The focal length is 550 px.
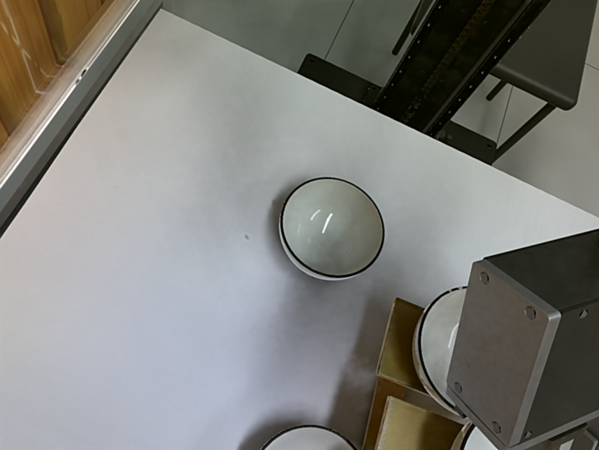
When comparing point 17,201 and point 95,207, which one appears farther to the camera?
point 17,201

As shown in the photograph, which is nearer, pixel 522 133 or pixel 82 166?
pixel 82 166

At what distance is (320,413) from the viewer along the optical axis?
56.0 centimetres

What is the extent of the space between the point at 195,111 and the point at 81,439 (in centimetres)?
37.6

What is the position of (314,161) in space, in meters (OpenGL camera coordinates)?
(0.018, 0.078, -0.670)

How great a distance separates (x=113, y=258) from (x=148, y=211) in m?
0.06

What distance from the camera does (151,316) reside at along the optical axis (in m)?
0.56

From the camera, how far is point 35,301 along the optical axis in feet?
1.77

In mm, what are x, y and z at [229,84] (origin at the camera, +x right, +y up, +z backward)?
(-88, 176, -684)

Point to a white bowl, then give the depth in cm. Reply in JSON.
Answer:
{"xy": [322, 235], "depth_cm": 62.5}

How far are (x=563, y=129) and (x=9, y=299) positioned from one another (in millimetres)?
1751

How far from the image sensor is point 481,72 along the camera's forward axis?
0.92m

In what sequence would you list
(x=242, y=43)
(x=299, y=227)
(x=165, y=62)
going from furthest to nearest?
(x=242, y=43)
(x=165, y=62)
(x=299, y=227)

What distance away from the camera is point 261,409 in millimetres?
549

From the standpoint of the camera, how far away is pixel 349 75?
127.7 cm

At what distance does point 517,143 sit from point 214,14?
40.51 inches

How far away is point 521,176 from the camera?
1.69 m

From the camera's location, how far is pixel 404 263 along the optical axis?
0.64 metres
